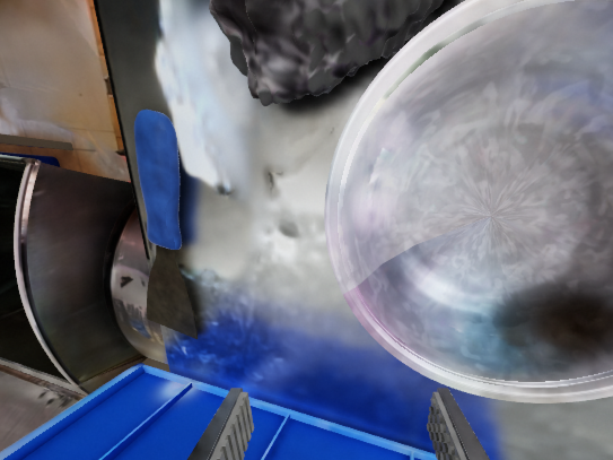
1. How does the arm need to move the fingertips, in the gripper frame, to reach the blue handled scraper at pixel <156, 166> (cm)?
left 13.9 centimetres, up 10.1 centimetres and forward 11.2 centimetres
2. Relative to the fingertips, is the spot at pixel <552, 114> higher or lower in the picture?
higher
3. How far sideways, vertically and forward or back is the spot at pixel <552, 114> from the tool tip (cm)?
right 10.7 centimetres, up 12.6 centimetres and forward 5.3 centimetres
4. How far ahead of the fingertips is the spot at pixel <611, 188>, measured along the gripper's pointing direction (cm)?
around 4.4 centimetres
